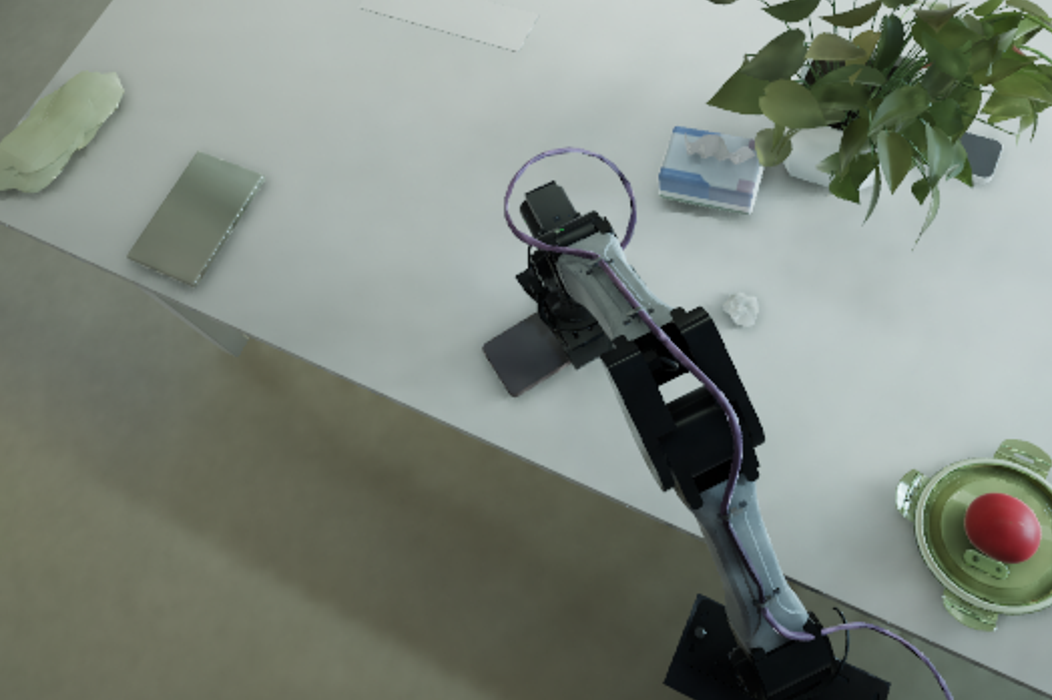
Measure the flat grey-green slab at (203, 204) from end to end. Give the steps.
Physical size ≈ 19.7 cm
Opposite edges: (160, 273), (231, 162)
Apparent size = √((231 - 160)² + (273 - 162)²) = 132 px
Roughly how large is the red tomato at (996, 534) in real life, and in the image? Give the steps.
Physical size ≈ 6.6 cm
Opposite edges: (980, 551), (1025, 505)
Apparent size = √((1025 - 980)² + (551 - 505)²) = 64 px
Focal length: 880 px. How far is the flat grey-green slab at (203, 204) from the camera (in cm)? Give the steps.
Depth = focal length · physical size / apparent size = 880 · 19.7 / 132 = 131.3 cm
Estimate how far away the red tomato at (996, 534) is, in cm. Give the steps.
Depth = focal length · physical size / apparent size = 880 · 6.6 / 64 = 90.8 cm
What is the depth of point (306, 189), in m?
1.304
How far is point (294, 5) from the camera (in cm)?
146.4
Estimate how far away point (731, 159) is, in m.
1.128
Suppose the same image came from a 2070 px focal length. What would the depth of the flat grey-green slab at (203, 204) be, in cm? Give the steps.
Depth = focal length · physical size / apparent size = 2070 · 19.7 / 132 = 308.9 cm
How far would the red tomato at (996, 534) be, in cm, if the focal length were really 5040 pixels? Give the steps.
Depth = focal length · physical size / apparent size = 5040 · 6.6 / 64 = 519.8 cm
